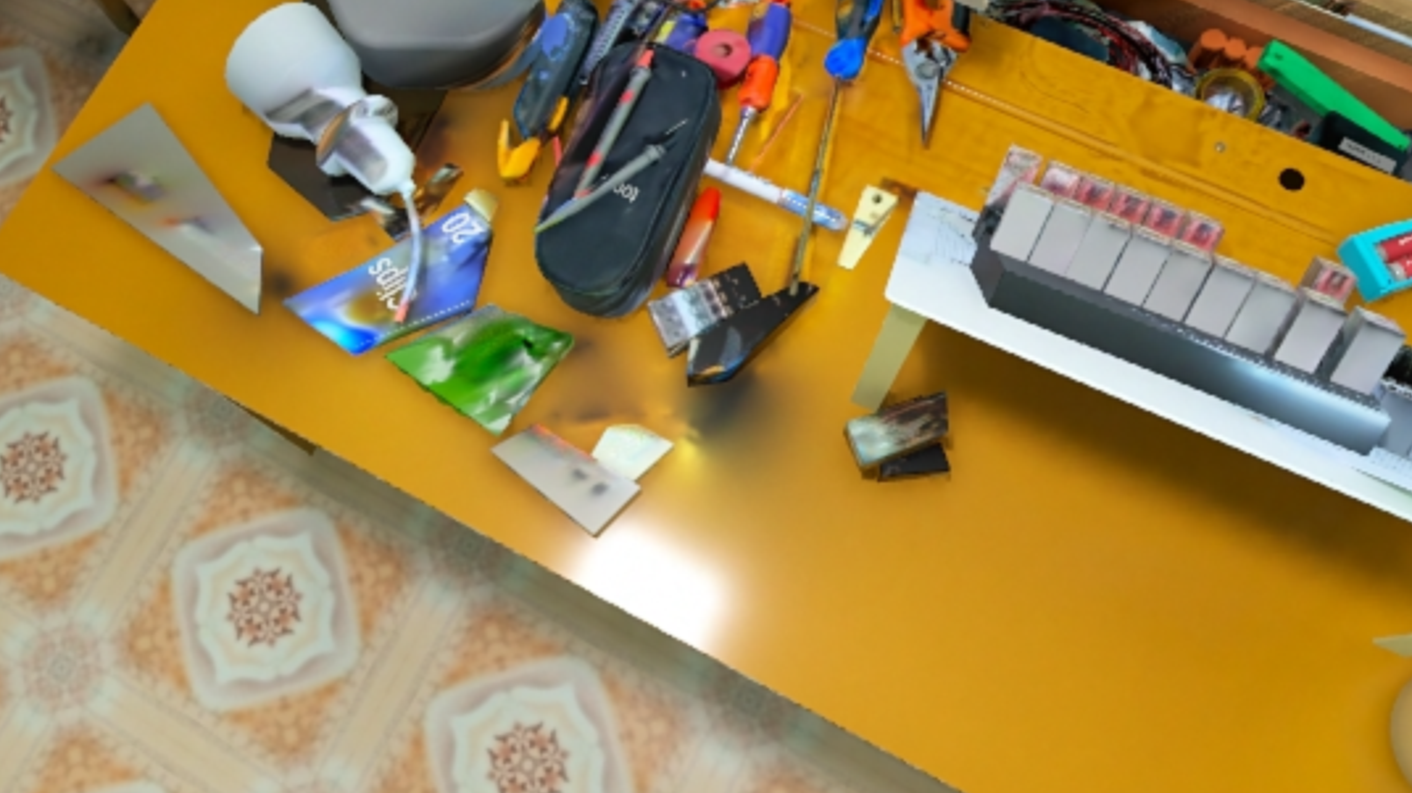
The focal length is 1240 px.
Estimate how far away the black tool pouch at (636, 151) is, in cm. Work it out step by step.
True span ≈ 20.3 cm
Edge pixels: (578, 310), (674, 48)
Span in pixels = √((674 - 578)² + (310 - 48)²) = 279 px
Distance from the camera = focal length × true span / span in pixels = 1240 × 20.3 / 279 = 90.2 cm
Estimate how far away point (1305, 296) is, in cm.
66.3
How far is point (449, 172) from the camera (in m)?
0.938
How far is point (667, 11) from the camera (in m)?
0.953
